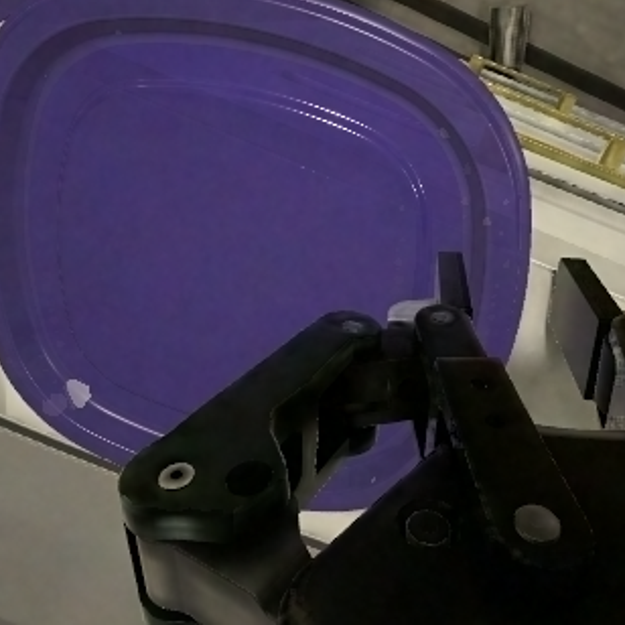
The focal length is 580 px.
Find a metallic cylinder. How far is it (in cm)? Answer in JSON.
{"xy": [510, 35], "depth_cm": 95.8}
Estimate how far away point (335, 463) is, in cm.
11.7
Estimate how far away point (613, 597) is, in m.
0.067
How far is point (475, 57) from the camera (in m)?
0.767
